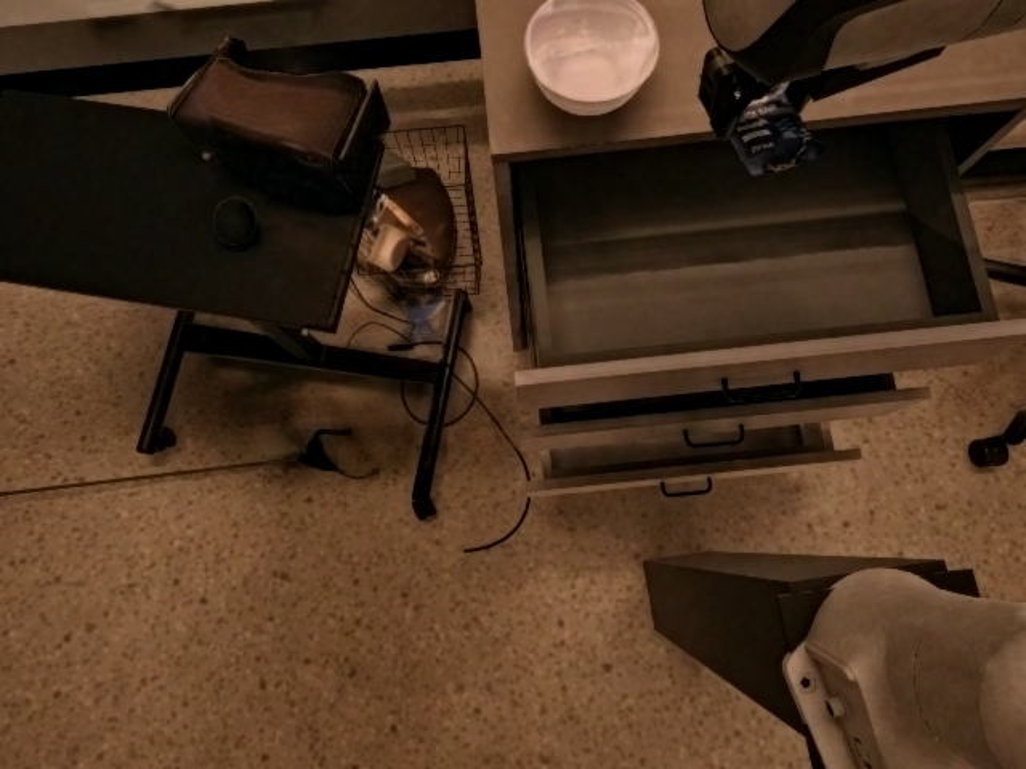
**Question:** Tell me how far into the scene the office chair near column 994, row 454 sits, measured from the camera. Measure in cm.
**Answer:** 140.7

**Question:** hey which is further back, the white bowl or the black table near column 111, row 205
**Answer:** black table

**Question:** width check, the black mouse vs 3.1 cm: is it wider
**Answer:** yes

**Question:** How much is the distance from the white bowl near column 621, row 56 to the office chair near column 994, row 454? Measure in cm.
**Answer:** 122.9

